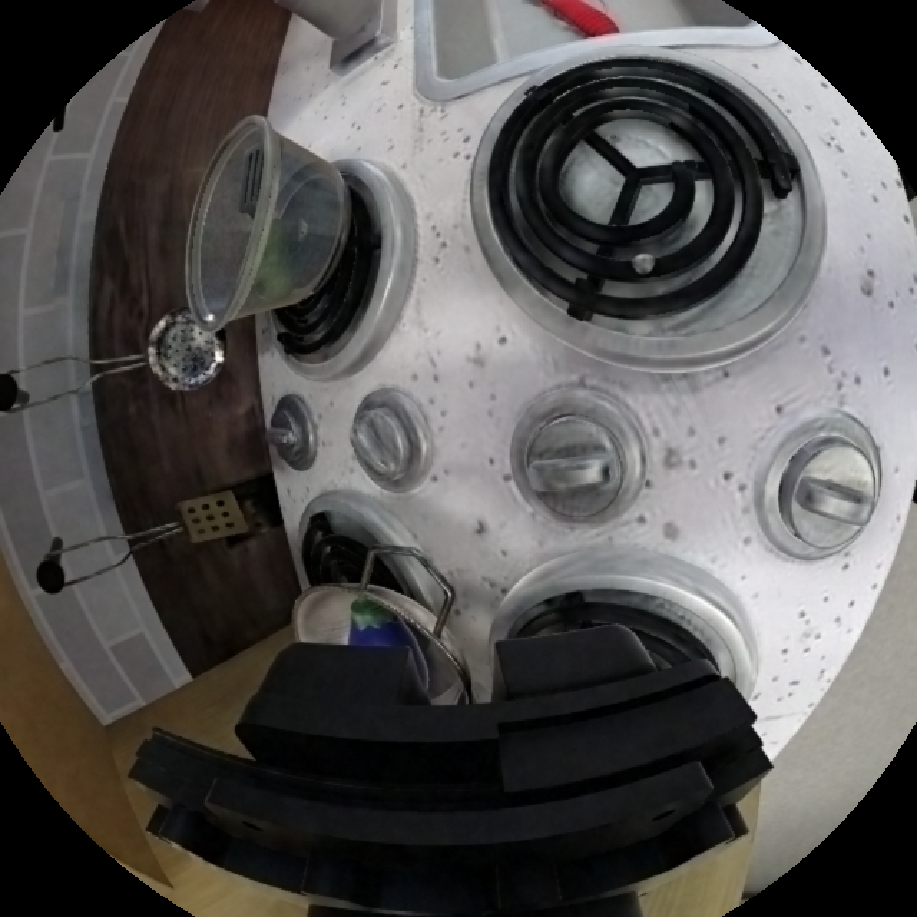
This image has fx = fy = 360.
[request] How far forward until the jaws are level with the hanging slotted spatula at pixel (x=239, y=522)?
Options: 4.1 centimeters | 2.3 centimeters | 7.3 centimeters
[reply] 7.3 centimeters
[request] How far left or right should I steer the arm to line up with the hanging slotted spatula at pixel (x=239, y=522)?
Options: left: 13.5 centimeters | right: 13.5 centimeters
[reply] left: 13.5 centimeters
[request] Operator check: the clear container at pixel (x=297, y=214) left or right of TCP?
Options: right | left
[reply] left
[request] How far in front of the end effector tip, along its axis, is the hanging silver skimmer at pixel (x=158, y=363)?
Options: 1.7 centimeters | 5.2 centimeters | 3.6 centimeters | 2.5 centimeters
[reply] 5.2 centimeters
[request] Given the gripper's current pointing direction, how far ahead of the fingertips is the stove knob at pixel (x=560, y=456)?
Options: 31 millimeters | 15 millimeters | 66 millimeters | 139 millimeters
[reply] 15 millimeters
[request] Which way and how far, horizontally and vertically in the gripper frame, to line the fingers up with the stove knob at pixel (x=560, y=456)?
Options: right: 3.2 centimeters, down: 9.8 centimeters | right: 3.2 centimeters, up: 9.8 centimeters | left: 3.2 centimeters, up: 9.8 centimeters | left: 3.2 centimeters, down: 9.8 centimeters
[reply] right: 3.2 centimeters, up: 9.8 centimeters
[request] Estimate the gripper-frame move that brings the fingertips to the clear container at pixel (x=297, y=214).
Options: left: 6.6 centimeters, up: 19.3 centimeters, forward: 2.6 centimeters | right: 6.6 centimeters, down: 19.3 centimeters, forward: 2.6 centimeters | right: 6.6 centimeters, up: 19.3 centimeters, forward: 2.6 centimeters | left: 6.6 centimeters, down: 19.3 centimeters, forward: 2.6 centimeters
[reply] left: 6.6 centimeters, up: 19.3 centimeters, forward: 2.6 centimeters
